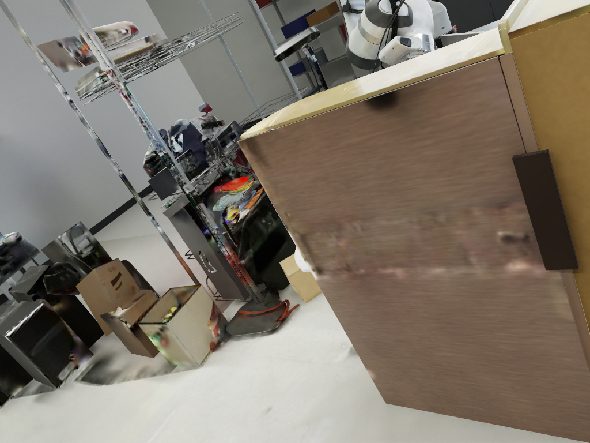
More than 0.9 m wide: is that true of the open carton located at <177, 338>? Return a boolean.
False
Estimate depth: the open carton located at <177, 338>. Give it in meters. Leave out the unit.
2.09
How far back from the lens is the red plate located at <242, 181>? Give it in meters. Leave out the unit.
2.21
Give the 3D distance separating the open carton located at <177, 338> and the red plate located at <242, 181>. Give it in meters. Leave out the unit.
0.80
